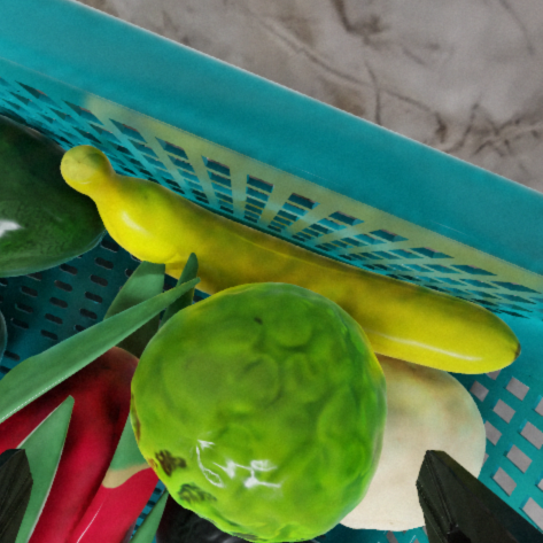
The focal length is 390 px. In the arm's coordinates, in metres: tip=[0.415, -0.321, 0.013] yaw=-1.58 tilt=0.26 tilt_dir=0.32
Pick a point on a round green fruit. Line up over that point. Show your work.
Round green fruit: at (293, 370)
Going straight down, the gripper lands at: (245, 353)
Error right in the picture: about 0.014 m
Error up in the picture: about 0.025 m, after correcting for the viewing angle (in raw pixels, the point is below the landing spot)
Picture right, in the arm's axes = (cos(yaw), sin(yaw)) = (cos(-1.58), sin(-1.58)) = (-0.009, -1.000)
Picture up, in the arm's axes = (-sin(yaw), cos(yaw)) = (1.000, -0.009)
Move = error right * picture right + error up * picture up = 0.014 * (-0.009, -1.000) + 0.025 * (1.000, -0.009) = (0.025, -0.014) m
Goal = tip + move = (0.415, -0.321) + (0.025, -0.014) = (0.440, -0.335) m
Distance to move = sqrt(0.025^2 + (-0.014)^2) = 0.029 m
Lined up already (within 0.02 m)? 0.029 >= 0.02, so no
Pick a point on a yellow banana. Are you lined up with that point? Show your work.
Yellow banana: at (156, 209)
Going straight down, the gripper lands at: (245, 353)
Error right in the picture: about -0.032 m
Error up in the picture: about 0.059 m
Picture right, in the arm's axes = (cos(yaw), sin(yaw)) = (cos(-1.58), sin(-1.58)) = (-0.009, -1.000)
Picture up, in the arm's axes = (-sin(yaw), cos(yaw)) = (1.000, -0.009)
Move = error right * picture right + error up * picture up = -0.032 * (-0.009, -1.000) + 0.059 * (1.000, -0.009) = (0.059, 0.031) m
Goal = tip + move = (0.415, -0.321) + (0.059, 0.031) = (0.474, -0.290) m
Distance to move = sqrt(0.059^2 + 0.031^2) = 0.067 m
Lined up (within 0.02 m)? 0.067 >= 0.02, so no
